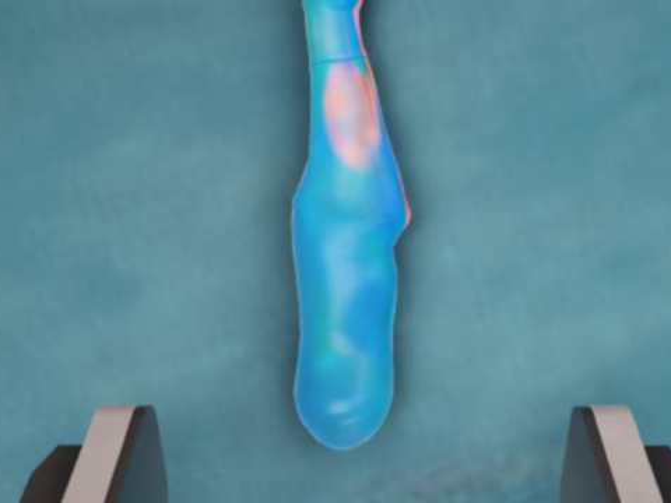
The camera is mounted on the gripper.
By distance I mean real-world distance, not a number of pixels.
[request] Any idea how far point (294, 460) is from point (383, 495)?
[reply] Approximately 0.020m.
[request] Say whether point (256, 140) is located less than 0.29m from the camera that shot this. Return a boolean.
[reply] True
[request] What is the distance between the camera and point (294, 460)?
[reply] Approximately 0.192m.
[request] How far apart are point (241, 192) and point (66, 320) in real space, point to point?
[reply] Approximately 0.044m.
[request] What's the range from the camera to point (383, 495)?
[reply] Approximately 0.192m.
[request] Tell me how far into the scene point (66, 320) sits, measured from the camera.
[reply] Approximately 0.191m.
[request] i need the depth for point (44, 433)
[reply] Approximately 0.193m.
